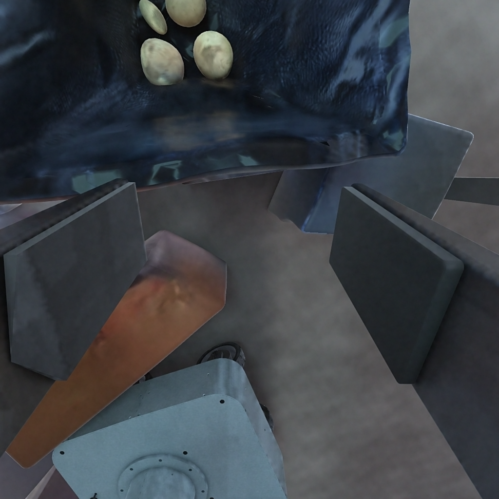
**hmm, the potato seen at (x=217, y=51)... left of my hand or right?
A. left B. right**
A

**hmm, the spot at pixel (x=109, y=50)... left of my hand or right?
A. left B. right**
A

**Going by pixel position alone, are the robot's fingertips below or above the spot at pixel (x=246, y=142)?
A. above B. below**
B

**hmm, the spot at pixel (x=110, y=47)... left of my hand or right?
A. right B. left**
B

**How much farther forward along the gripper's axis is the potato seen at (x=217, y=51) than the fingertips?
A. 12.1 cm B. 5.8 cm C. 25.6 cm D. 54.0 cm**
C

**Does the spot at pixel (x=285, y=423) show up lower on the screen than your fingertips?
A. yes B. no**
A

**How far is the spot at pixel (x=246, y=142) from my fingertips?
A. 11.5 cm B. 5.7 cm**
A

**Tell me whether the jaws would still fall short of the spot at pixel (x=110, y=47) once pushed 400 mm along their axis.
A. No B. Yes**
A

